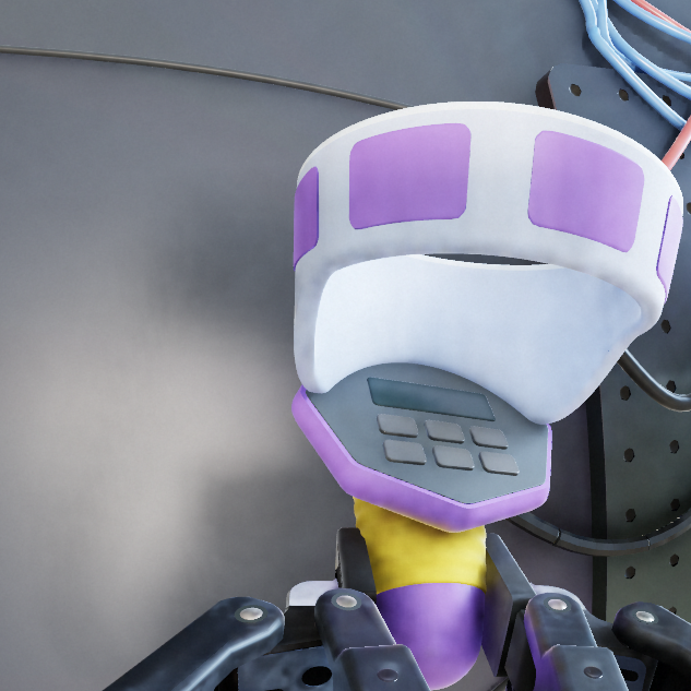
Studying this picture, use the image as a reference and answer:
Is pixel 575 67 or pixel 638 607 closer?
pixel 638 607

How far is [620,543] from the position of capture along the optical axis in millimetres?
229

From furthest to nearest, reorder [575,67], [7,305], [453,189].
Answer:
[575,67] > [7,305] > [453,189]

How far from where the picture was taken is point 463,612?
0.442 ft

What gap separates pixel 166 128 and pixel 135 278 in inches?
2.35

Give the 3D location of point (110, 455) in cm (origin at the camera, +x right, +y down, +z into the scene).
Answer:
(-8.5, 3.9, 21.9)

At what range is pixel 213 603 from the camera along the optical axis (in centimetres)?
22.3

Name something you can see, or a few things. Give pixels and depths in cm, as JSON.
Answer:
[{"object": "cord", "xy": [570, 544], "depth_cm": 22.3}, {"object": "toy", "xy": [384, 406], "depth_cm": 16.0}]

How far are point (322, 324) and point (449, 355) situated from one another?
1.77 inches

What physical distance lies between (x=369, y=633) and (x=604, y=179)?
9.1 cm

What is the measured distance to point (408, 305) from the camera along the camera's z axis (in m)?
0.183

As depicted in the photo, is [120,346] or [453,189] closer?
[453,189]

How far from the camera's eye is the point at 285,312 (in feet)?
0.765

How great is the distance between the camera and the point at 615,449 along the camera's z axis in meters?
0.244

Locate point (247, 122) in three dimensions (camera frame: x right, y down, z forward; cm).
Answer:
(-3.5, -8.6, 23.4)

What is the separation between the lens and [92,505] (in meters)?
0.216

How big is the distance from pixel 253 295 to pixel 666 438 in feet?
0.589

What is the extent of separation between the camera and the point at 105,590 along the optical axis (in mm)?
215
